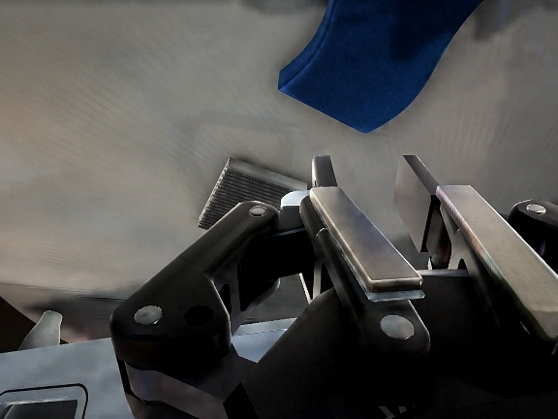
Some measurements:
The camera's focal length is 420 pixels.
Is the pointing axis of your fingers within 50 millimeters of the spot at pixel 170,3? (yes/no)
No
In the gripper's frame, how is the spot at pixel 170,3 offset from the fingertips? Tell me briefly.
Shift 88 millimeters left, 59 millimeters up and 80 millimeters forward.
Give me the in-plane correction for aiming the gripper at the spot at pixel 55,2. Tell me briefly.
148 millimeters left and 59 millimeters up should do it.
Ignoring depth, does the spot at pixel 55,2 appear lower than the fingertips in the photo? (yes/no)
No.
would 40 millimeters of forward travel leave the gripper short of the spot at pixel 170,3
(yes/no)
Yes
